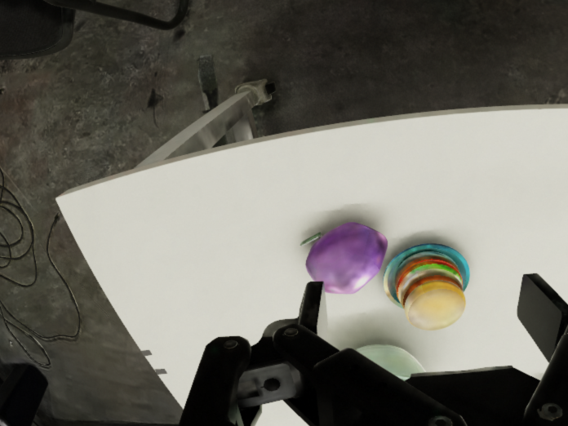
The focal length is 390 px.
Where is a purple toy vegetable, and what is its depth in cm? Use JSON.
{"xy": [357, 247], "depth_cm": 36.3}
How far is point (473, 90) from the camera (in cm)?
103.9
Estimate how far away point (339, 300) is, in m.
0.464
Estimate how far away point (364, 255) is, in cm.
36.2
